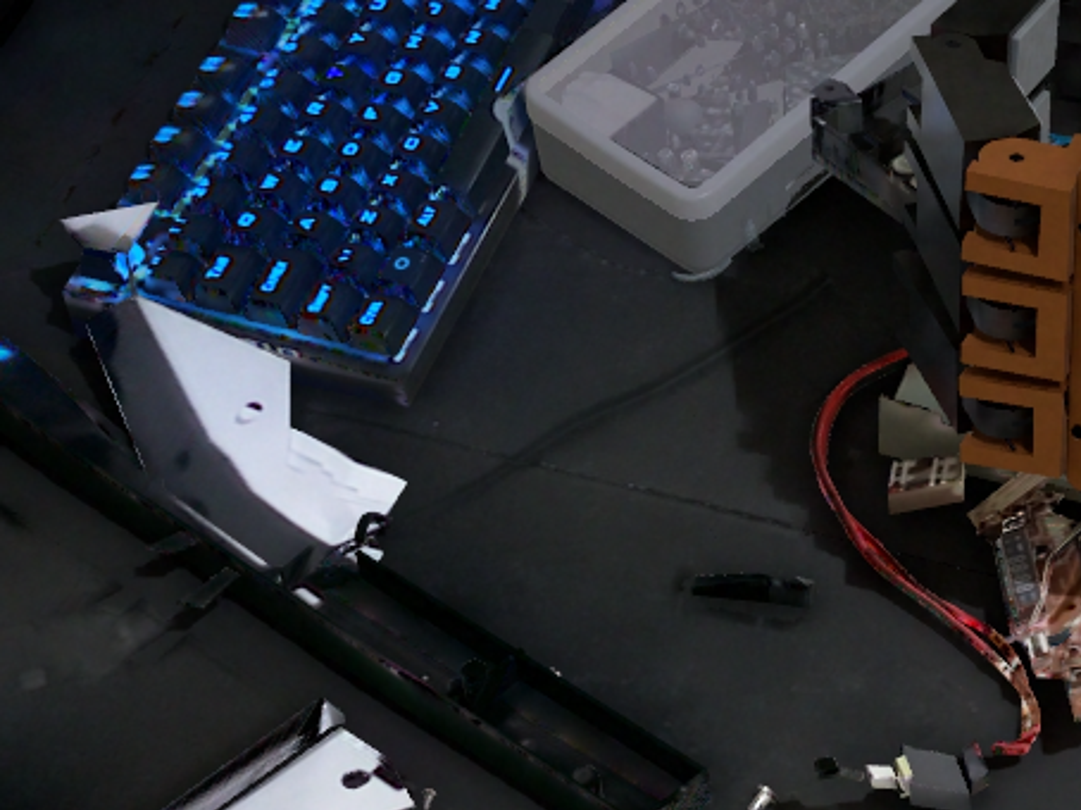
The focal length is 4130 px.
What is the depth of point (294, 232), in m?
1.459
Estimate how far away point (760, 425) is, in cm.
142.7
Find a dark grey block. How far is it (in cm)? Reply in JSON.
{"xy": [932, 780], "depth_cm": 130.0}
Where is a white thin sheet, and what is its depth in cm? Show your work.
Position in the image: (232, 458)
Edge pixels: (140, 460), (264, 350)
Apparent size = √((264 − 140)² + (460 − 350)²) = 166 px
True size ≈ 5.8 cm
Depth = focal length × true size ÷ apparent size = 4130 × 5.8 ÷ 166 = 144.3 cm
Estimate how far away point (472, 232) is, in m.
1.475
